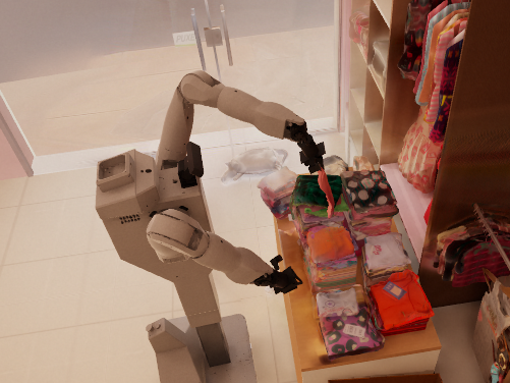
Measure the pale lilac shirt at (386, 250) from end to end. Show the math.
Physical span ≈ 16.8 cm
Opposite edges: (365, 255), (403, 247)
Span in the image = √((403 - 365)² + (255 - 247)²) = 39 px
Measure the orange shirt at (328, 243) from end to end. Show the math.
Physical span ≈ 17.5 cm
Opposite edges: (310, 248), (350, 239)
Span in the image = √((350 - 310)² + (248 - 239)²) = 41 px
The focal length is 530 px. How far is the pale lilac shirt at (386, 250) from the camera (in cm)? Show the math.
Depth = focal length · physical span / span in the image = 530 · 16.8 / 39 = 228.3 cm
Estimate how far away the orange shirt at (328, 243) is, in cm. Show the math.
Depth = focal length · physical span / span in the image = 530 · 17.5 / 41 = 226.2 cm
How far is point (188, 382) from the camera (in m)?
2.75
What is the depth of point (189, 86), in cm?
194.4
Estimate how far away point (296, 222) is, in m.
2.45
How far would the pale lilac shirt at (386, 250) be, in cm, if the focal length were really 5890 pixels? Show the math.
Depth = focal length · physical span / span in the image = 5890 · 16.8 / 39 = 2537.2 cm
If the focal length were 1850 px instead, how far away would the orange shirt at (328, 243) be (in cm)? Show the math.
Depth = focal length · physical span / span in the image = 1850 · 17.5 / 41 = 789.6 cm
